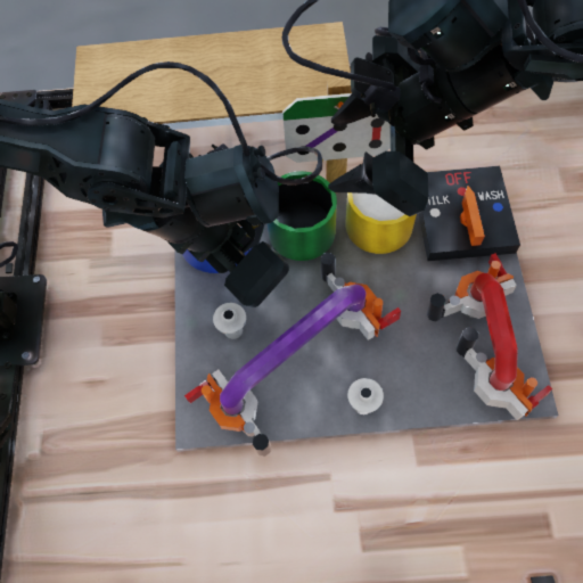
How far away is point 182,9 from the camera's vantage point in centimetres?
224.8

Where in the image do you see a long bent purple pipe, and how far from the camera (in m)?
(232, 397), 0.702 m

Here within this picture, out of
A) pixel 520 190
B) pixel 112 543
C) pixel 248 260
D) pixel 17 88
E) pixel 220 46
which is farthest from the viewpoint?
pixel 17 88

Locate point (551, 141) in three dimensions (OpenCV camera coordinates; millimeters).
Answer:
(375, -216, 955)

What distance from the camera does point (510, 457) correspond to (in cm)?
76.7

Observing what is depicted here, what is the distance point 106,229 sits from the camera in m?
0.921

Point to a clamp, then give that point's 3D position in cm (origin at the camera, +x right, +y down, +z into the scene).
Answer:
(517, 404), at (24.6, 12.4, 72.2)

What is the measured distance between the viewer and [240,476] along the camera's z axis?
770mm

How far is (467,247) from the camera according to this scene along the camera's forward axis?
84.5 centimetres

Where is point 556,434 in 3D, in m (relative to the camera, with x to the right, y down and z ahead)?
(0.310, 0.167, 0.776)

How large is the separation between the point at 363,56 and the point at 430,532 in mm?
1725

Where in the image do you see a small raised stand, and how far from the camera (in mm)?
(174, 126), 810 mm

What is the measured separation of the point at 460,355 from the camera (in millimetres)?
807

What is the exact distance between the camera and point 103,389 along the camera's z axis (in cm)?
82.2

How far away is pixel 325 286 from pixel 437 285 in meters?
0.144

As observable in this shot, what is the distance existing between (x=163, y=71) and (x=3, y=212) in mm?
317

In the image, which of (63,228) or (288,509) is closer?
(288,509)

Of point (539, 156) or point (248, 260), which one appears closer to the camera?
point (248, 260)

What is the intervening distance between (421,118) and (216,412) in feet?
1.242

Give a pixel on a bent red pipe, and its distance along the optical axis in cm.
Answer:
(503,335), 70.5 cm

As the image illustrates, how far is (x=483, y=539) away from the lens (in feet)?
2.397
